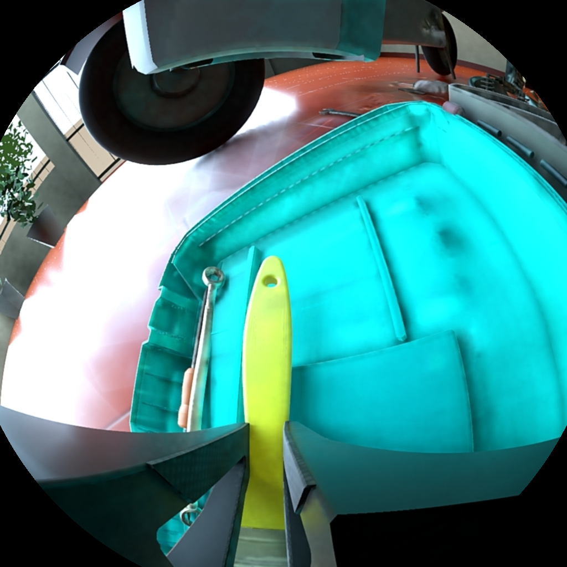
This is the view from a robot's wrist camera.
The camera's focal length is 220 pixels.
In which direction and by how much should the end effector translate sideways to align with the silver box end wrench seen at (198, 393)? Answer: 4.9 cm to the left, roughly.
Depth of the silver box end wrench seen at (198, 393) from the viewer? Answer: Maybe 12.2 cm.
